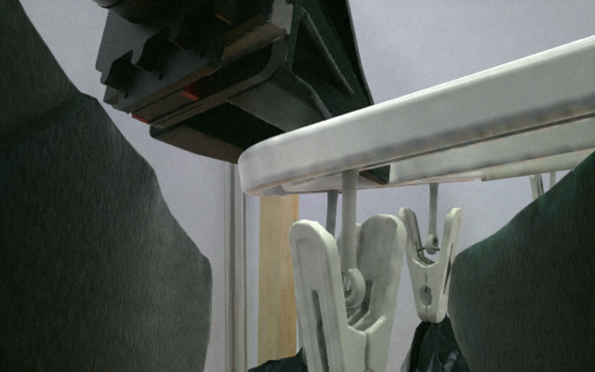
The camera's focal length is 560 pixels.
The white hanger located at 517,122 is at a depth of 10.3 centimetres.
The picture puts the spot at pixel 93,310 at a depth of 4.6 centimetres.
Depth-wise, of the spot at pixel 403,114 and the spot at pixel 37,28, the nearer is the spot at pixel 403,114.
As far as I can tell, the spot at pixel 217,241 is 85.5 centimetres from the camera.
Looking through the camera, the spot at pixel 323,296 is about 13.3 centimetres away.
